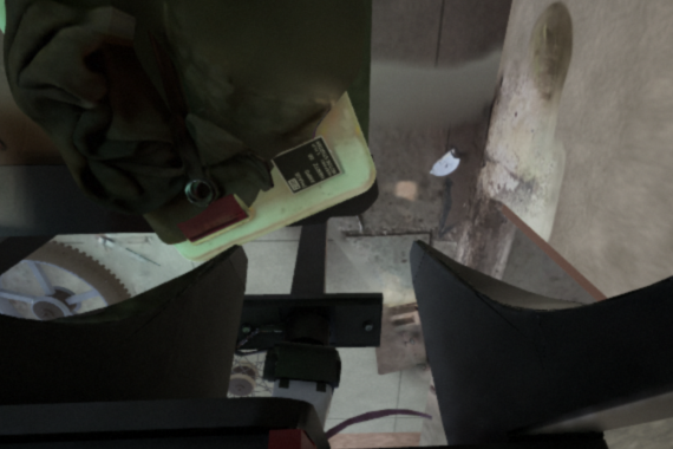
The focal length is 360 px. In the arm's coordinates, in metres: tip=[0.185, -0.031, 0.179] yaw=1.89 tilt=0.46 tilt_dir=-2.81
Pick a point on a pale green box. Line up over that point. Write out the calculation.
Pale green box: pixel (330, 161)
Where the gripper would land: (330, 134)
Error right in the image ≈ -0.002 m
Error up in the image ≈ -0.022 m
Image right, in the arm's axes = (cos(yaw), sin(yaw)) = (cos(1.89), sin(1.89)) = (-0.314, 0.949)
Image up, in the arm's axes = (-sin(yaw), cos(yaw)) = (-0.949, -0.314)
Move = error right × image right + error up × image up = -0.002 × (-0.314, 0.949) + (-0.022) × (-0.949, -0.314) = (0.022, 0.005) m
Target = tip + move = (0.185, -0.031) + (0.022, 0.005) = (0.207, -0.026) m
Length of the move = √(0.022² + 0.005²) = 0.023 m
Lined up before moving (within 0.02 m)? 0.023 ≥ 0.02, so no
